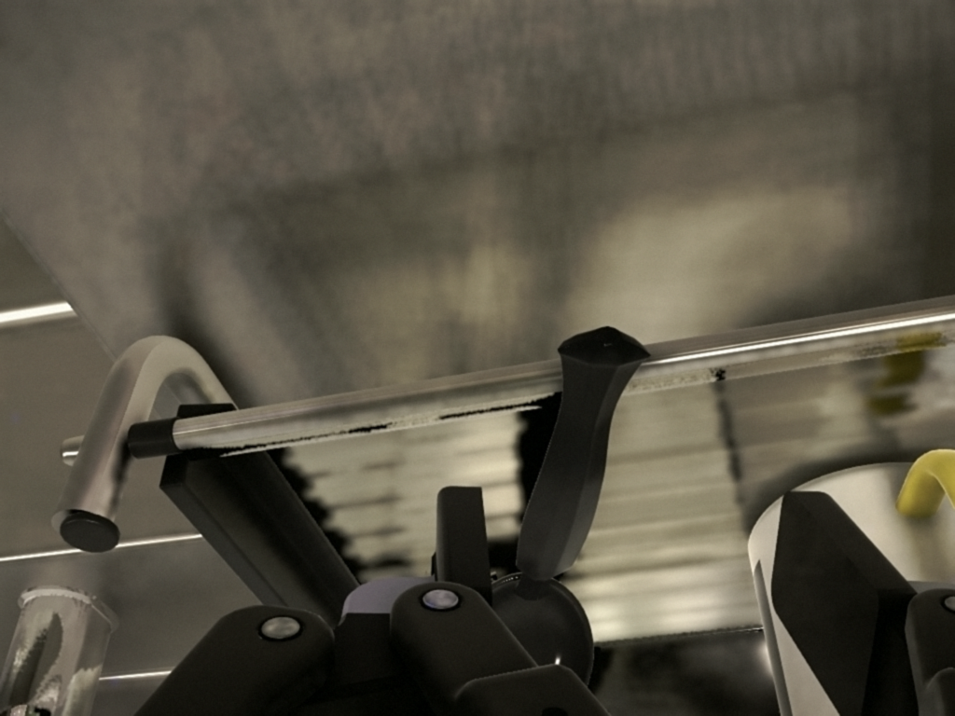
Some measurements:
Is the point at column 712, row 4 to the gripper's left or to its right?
The answer is right.

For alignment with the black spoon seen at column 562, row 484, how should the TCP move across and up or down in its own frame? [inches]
The gripper should go 0.1 inches right and 1.4 inches down.

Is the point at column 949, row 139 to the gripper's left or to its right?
The answer is right.

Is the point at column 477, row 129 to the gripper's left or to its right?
The answer is left.

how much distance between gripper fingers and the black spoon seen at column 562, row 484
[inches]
4.3 inches, roughly.

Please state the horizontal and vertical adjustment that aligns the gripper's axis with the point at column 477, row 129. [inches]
The alignment correction needed for the point at column 477, row 129 in gripper coordinates is 0.9 inches left and 2.4 inches up.

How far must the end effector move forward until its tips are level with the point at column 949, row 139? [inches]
5.1 inches or so.

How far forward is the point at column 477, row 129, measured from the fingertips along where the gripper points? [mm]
Approx. 132 millimeters.

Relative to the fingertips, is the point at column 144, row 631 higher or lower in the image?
The point at column 144, row 631 is lower in the image.

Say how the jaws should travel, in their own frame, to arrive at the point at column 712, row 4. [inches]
The hand-frame displacement from the fingertips to the point at column 712, row 4 is 1.5 inches right, 3.7 inches up and 4.3 inches forward.

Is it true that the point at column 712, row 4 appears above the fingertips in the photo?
Yes.

